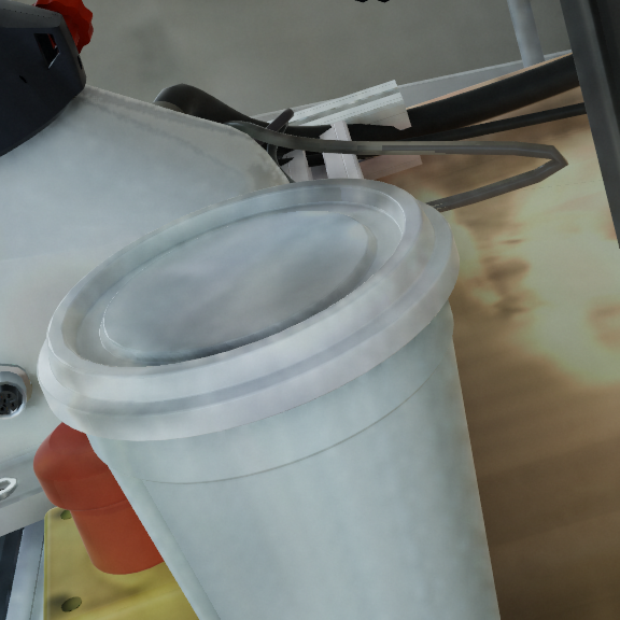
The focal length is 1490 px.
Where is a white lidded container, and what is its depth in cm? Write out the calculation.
Location: (301, 411)
Opposite edges: (87, 436), (461, 393)
Span in the image = sqrt((461 - 87)^2 + (436 - 393)^2) = 376 px
Actual span: about 7.8 cm
Distance from the camera = focal length * actual span / span in the image = 1490 * 7.8 / 376 = 30.9 cm
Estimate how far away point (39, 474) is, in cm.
40.4
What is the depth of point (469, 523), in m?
0.32
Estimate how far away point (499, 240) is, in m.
0.64
